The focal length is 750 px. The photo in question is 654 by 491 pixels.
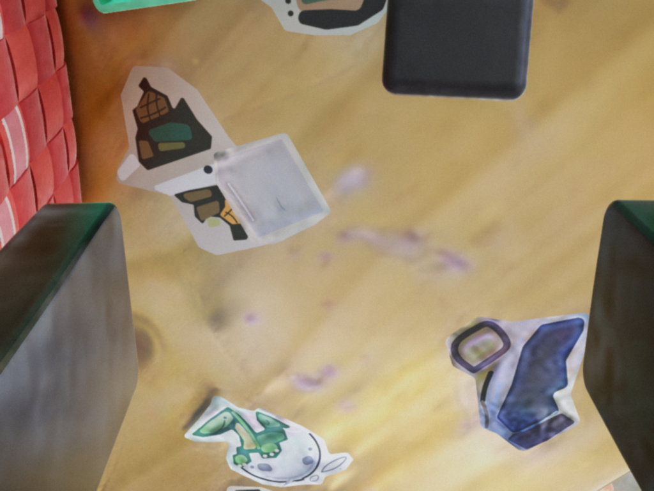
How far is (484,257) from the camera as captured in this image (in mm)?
257

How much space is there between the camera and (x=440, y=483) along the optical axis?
1.027ft

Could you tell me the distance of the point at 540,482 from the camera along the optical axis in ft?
1.019

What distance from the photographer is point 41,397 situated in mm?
53

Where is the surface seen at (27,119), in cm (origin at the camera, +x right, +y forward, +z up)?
(-7.7, 19.4, 3.2)

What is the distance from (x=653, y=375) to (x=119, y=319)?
1.92 inches

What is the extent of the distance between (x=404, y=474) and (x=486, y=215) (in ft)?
0.405

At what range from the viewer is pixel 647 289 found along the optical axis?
6.5 cm

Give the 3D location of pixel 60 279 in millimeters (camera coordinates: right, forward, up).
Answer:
(-20, 57, -3)

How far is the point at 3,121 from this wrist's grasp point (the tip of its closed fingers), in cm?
13.2

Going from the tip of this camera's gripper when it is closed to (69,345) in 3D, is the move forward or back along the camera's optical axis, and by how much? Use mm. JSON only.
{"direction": "back", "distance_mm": 22}

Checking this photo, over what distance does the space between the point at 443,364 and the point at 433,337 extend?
13mm

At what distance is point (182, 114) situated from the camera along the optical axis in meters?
0.235

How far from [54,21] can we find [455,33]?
0.405 feet

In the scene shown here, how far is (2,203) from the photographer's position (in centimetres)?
17.9

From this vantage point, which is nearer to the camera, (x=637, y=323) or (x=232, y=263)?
(x=637, y=323)

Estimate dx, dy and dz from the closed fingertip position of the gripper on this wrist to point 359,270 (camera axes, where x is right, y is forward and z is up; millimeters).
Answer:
(8, 182, -5)

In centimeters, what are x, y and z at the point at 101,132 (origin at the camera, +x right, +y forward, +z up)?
(-7.1, 23.9, 3.6)

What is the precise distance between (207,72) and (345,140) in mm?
47

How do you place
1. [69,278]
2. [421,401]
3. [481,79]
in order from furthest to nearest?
[421,401] > [481,79] > [69,278]

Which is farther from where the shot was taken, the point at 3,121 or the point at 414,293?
the point at 414,293

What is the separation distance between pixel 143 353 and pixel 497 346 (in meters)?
0.132

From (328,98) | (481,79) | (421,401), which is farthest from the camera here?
(421,401)

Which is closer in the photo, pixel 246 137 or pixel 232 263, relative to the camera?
pixel 246 137

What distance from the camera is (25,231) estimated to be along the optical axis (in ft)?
0.215

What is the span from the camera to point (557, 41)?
21.9 cm

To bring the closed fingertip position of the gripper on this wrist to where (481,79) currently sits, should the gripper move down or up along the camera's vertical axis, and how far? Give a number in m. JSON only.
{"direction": "up", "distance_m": 0.035}
